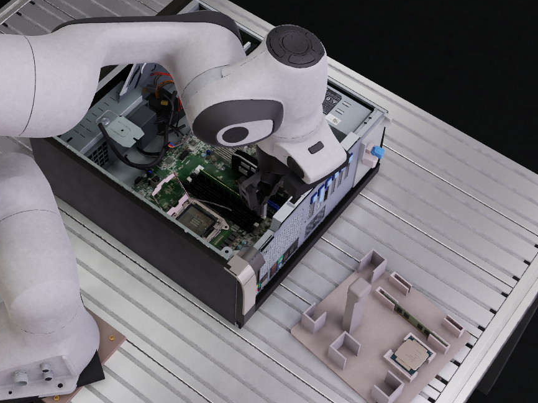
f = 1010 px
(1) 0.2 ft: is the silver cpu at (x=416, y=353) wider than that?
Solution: No
